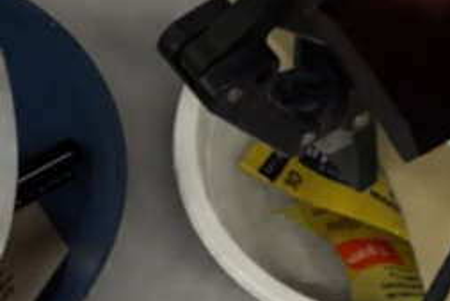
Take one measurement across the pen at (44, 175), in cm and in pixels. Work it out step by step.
Physical size: about 1.3 cm
Endpoints: (33, 155), (53, 190)
Size in pixels = sqrt((53 - 33)^2 + (190 - 155)^2) = 40 px
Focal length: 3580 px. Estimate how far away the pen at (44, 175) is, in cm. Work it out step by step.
Depth = focal length * physical size / size in pixels = 3580 * 1.3 / 40 = 116.3 cm
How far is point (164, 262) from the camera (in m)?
1.185
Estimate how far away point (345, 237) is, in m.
1.175
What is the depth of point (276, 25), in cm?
97.6
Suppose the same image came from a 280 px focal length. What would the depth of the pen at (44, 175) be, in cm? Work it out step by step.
Depth = focal length * physical size / size in pixels = 280 * 1.3 / 40 = 9.1 cm
